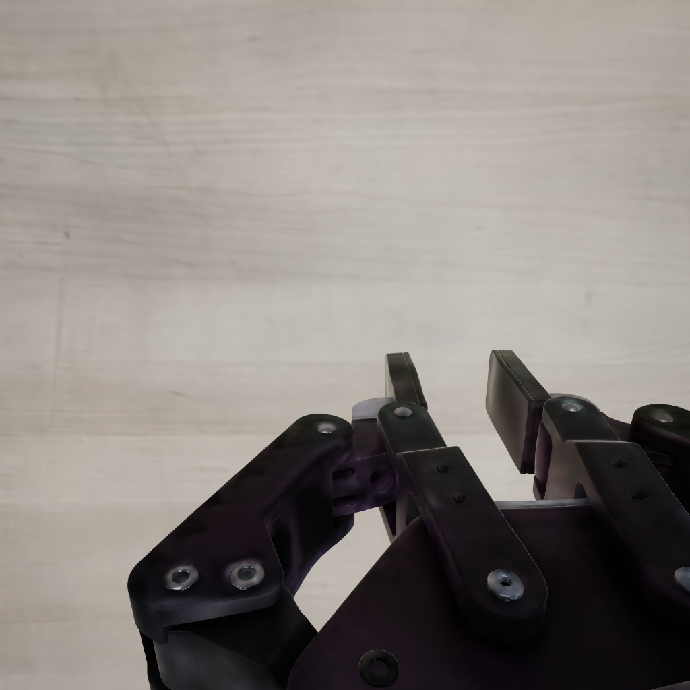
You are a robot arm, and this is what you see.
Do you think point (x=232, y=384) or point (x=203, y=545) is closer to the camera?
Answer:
point (x=203, y=545)
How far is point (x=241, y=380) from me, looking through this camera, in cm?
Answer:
about 27.5 cm
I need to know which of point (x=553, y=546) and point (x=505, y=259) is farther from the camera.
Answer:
point (x=505, y=259)
